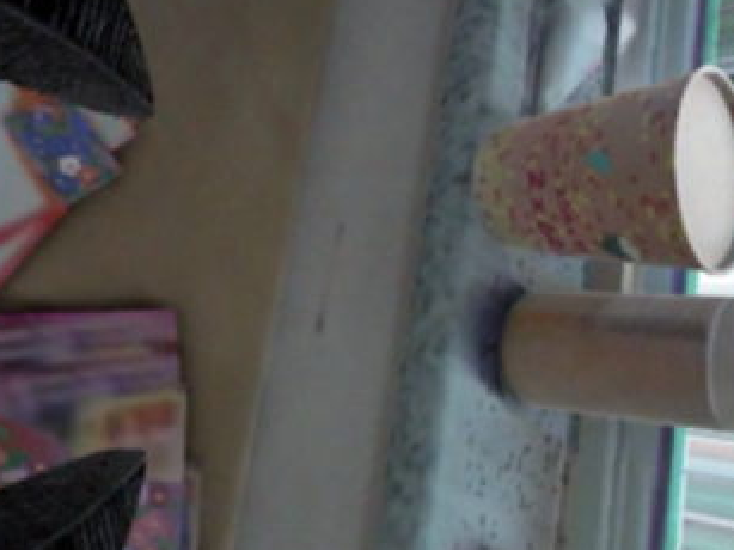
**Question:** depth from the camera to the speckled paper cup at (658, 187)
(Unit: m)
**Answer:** 0.297

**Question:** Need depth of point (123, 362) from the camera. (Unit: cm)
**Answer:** 43.8

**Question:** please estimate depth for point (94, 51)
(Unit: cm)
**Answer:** 14.8

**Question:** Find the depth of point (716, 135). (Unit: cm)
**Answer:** 33.3

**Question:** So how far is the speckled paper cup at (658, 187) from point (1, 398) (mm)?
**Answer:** 321

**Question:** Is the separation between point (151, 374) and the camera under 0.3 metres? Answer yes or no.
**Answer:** No

